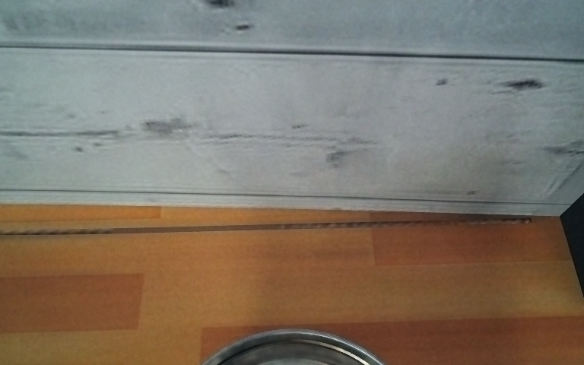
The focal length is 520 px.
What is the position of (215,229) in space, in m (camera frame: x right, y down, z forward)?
(-0.041, 0.025, 0.277)

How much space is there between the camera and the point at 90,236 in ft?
0.904

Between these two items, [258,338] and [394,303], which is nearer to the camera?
[258,338]

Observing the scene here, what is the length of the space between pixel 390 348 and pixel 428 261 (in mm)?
49

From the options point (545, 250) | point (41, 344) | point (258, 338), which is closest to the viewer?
point (258, 338)

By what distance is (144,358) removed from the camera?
24.5cm

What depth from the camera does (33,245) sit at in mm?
273

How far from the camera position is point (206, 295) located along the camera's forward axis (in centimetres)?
26.0

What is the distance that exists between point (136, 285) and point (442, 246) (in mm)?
158

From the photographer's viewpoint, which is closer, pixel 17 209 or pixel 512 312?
pixel 512 312

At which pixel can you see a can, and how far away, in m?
[313,334], 0.126 m

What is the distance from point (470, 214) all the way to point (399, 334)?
77mm

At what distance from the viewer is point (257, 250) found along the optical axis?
0.271 m

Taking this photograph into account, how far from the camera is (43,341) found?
249mm

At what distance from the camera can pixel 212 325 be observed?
0.253 m

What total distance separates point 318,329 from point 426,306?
0.055m

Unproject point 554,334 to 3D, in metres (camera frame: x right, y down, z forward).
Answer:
(0.126, 0.072, 0.250)

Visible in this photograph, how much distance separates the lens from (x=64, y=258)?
10.61 inches
